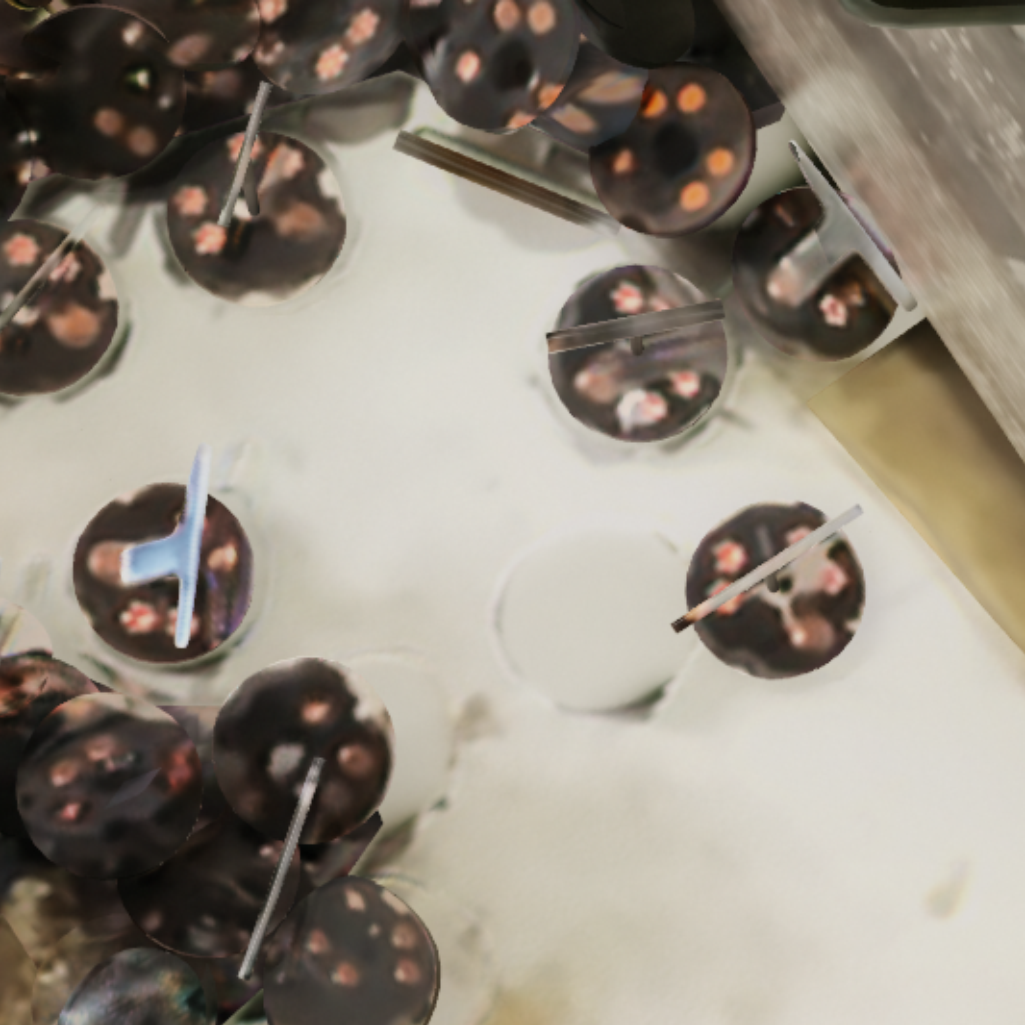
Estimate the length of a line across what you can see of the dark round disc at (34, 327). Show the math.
Actual span ~ 2.5 cm
Edge pixels: (12, 221), (48, 393)
Apparent span = sqrt((48 - 12)**2 + (393 - 221)**2) = 176 px
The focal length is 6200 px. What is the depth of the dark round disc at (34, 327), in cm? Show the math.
Distance = focal length * actual span / apparent span = 6200 * 2.5 / 176 = 88.1 cm
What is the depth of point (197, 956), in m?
0.846
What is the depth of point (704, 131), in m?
0.876
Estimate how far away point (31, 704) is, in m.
0.848
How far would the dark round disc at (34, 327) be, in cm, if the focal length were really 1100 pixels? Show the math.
Distance = focal length * actual span / apparent span = 1100 * 2.5 / 176 = 15.6 cm
